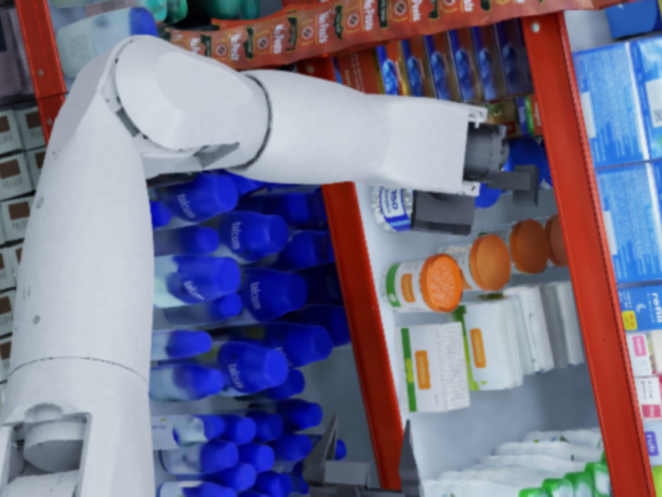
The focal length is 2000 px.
Find the real distance, not the image one, between the cotton swab box at <446, 367> and the spot at <586, 72>. Use m. -> 0.41
Which object lies further away from the lens, the spot at <586, 72> or the spot at <222, 450>? -> spot at <222, 450>
Tell me how far it is between the spot at <478, 478> and the spot at <102, 461>. Use m. -> 0.88
Quick one: depth of the cotton swab box at <446, 367>, in m? -> 2.30
camera distance: the spot at <102, 461> less than the spot at <478, 478>? -> Yes
Quick one: depth of the spot at <106, 46>, in m? -> 2.36
Tell me the distance between the camera and the spot at <246, 390>. Use m. -> 2.42
